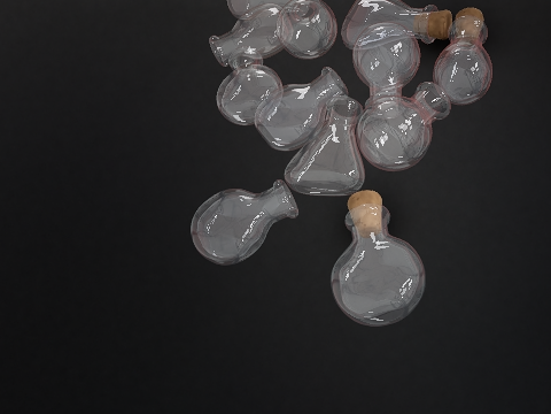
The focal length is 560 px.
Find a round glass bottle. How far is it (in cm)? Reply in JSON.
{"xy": [394, 140], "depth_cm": 12.5}
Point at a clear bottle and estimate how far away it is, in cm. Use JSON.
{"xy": [364, 292], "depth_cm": 11.2}
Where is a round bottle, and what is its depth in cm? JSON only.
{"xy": [263, 79], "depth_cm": 16.0}
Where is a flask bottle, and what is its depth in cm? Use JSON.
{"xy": [330, 168], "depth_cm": 13.2}
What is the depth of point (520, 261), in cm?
11.6
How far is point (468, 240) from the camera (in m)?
0.123
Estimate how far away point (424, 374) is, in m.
0.110
